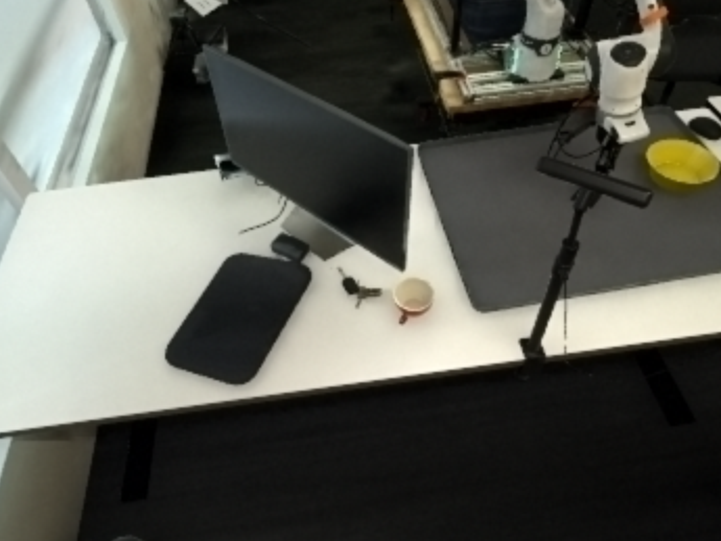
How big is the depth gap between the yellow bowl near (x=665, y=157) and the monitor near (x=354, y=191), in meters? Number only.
0.36
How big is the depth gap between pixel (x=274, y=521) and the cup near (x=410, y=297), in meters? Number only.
0.43
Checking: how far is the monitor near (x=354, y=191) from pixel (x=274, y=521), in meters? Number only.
1.14
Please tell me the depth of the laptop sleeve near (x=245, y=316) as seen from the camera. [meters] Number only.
1.27
